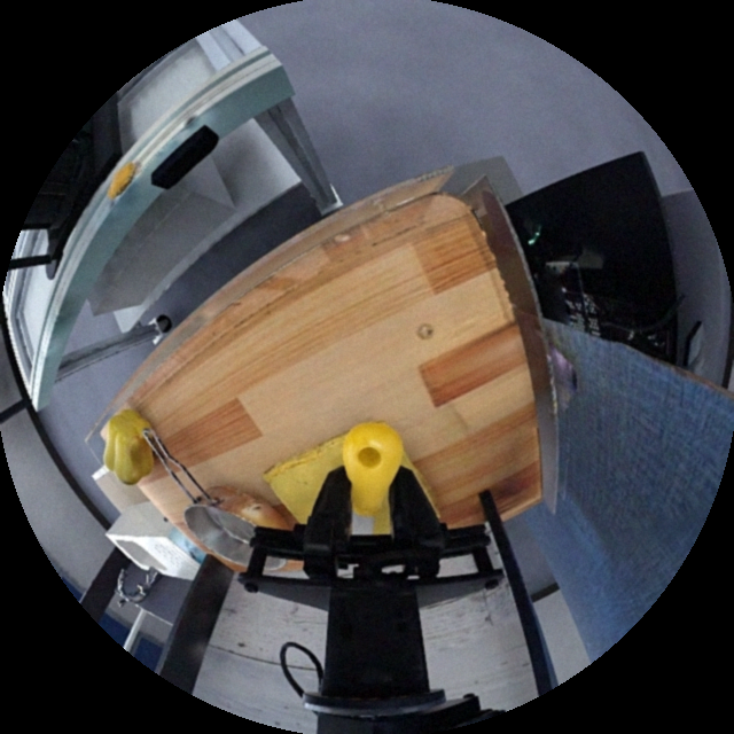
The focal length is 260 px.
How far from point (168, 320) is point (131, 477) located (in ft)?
2.32

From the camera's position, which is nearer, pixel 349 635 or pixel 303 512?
pixel 349 635

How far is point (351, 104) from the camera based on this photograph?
449mm

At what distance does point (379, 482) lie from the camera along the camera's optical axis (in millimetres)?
106

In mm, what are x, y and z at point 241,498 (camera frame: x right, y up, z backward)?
(-99, -103, -167)

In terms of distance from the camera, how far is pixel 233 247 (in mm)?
592

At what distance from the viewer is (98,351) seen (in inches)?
14.41

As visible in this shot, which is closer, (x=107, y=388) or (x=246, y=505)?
(x=246, y=505)

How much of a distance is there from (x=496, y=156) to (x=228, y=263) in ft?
2.71

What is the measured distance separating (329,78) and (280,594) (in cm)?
101.2

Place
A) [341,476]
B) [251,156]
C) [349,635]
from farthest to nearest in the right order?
[251,156] > [341,476] > [349,635]

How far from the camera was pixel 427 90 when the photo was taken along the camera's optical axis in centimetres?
41.9

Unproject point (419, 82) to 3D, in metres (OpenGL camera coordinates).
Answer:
(0.156, 0.849, -0.408)

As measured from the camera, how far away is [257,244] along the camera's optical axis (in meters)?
0.59

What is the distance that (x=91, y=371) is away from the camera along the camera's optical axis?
72.5 cm

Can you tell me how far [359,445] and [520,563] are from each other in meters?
1.95

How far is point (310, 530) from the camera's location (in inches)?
3.15
